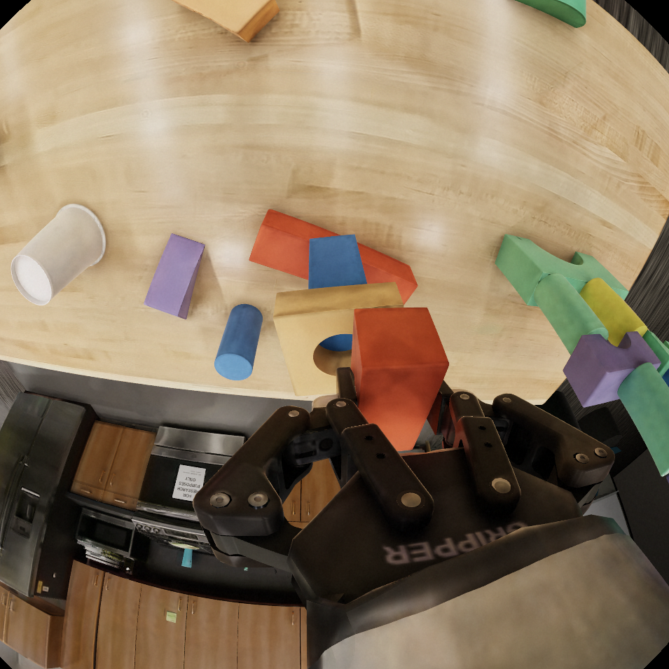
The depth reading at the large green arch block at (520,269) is 10.2 inches.
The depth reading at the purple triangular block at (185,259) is 10.8 inches.
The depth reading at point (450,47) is 6.5 inches.
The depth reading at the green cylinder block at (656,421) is 4.6 inches.
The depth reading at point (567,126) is 7.7 inches.
